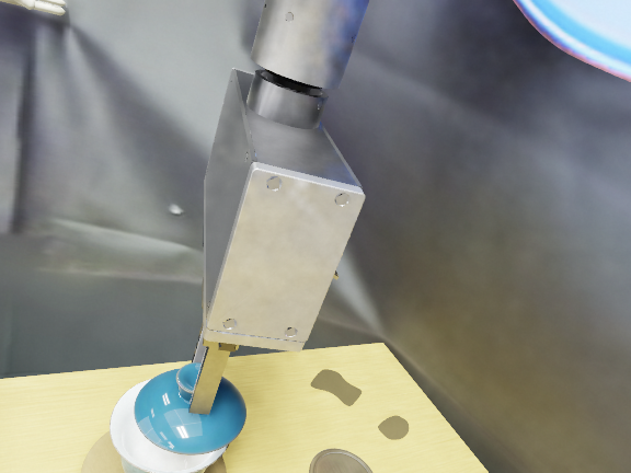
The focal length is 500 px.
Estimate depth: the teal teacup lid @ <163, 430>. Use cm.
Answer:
Maybe 30.1 cm.
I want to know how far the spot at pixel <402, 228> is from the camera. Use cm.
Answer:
Approximately 49.7 cm.
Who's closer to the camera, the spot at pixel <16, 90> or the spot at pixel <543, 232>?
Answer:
The closer one is the spot at pixel <543, 232>.
